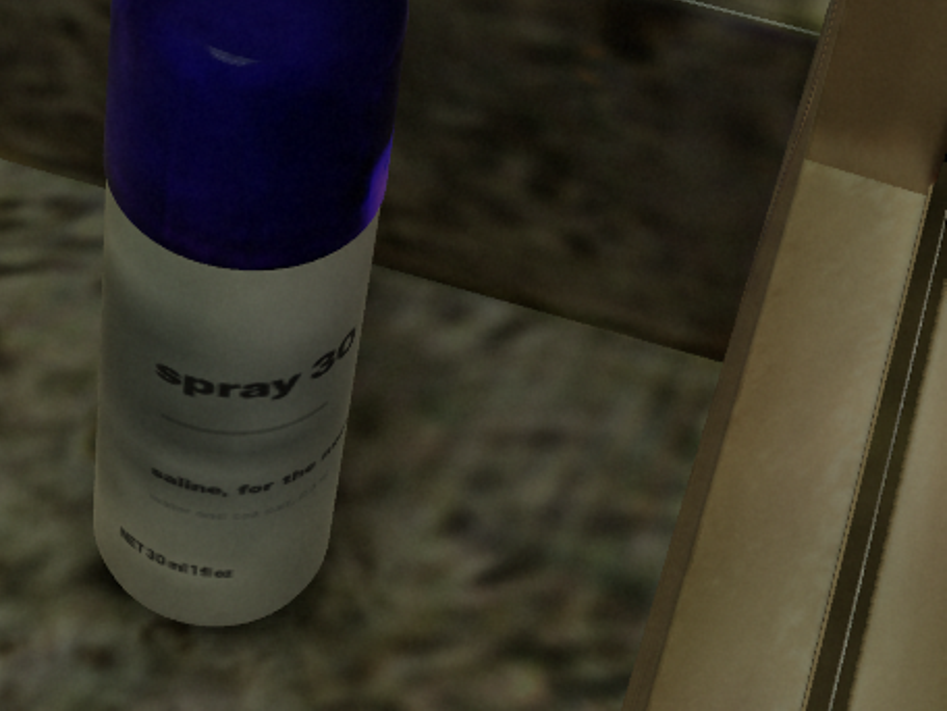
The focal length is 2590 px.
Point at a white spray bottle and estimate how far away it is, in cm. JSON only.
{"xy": [185, 529], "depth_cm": 36.3}
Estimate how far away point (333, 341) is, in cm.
33.9
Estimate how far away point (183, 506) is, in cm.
35.9
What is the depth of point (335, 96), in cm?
30.1
